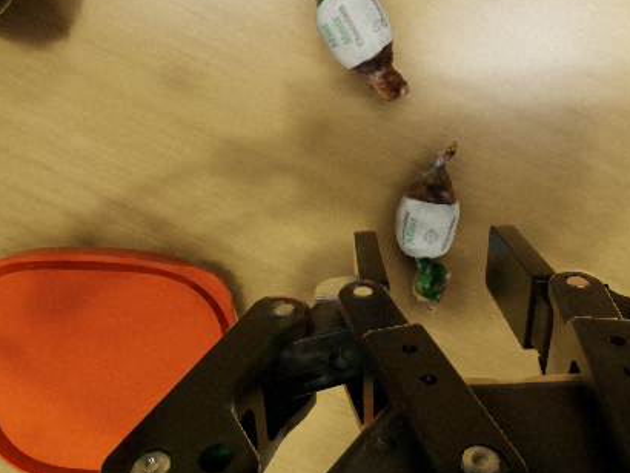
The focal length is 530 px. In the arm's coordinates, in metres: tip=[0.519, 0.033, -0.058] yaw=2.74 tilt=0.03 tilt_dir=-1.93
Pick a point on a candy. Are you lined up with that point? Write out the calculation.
Candy: at (423, 205)
Where the gripper would land: (421, 234)
Gap right in the image ≈ 0.001 m
Gap up in the image ≈ 0.011 m
Image right, in the arm's axes = (cos(yaw), sin(yaw)) = (cos(2.74), sin(2.74)) = (-0.920, 0.391)
Image up, in the arm's axes = (-sin(yaw), cos(yaw)) = (-0.391, -0.920)
Move = gap right * image right + gap up * image up = 0.001 * (-0.920, 0.391) + 0.011 * (-0.391, -0.920) = (-0.005, -0.010) m
New position = tip + move = (0.519, 0.033) + (-0.005, -0.010) = (0.514, 0.023) m
Length of the move = sqrt((-0.005)^2 + (-0.010)^2) = 0.011 m
Lined up (within 0.02 m)? 0.011 < 0.02, so yes
